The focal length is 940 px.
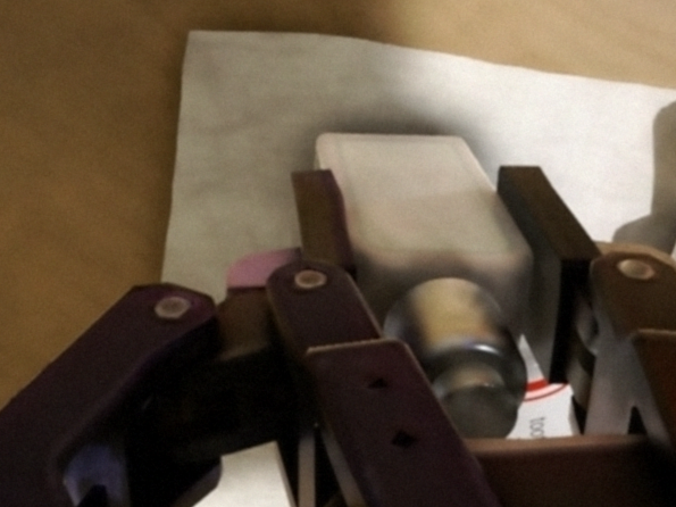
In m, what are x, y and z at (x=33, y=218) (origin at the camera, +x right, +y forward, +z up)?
(-0.068, 0.205, 0.008)

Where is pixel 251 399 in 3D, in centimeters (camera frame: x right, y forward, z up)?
(-1.2, 12.8, -1.9)

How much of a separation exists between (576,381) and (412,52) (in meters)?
0.081

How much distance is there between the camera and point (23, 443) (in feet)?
0.317

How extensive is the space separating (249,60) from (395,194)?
1.77 inches

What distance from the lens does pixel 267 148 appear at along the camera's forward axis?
0.652 feet

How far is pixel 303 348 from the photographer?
112mm

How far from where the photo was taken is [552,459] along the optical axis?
4.04 inches

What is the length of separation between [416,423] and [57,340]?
14.7 cm

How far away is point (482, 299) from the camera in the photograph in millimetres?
143

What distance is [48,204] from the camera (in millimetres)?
204

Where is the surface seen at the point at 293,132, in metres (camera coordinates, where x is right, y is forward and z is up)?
(-0.009, 0.198, 0.026)

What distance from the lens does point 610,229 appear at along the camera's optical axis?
218mm

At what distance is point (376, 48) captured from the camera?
191mm

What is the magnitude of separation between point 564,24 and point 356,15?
0.043 m

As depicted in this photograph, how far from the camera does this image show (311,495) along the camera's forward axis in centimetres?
11.0
